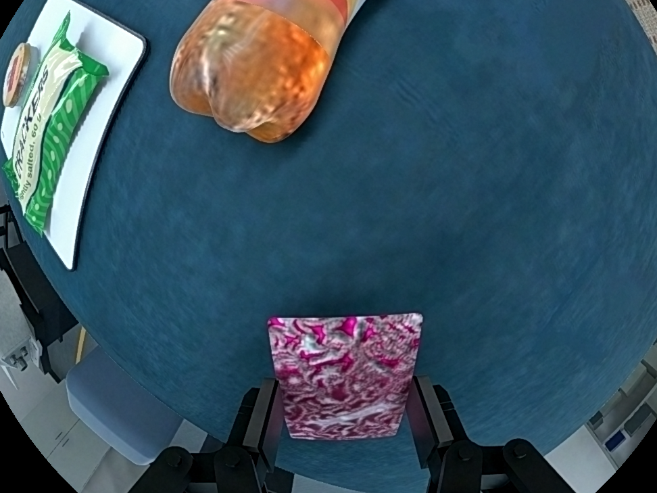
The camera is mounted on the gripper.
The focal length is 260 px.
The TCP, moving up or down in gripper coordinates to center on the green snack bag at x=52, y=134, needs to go 5.2 inches up.
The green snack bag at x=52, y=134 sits 10.2 inches from the gripper's fingertips.
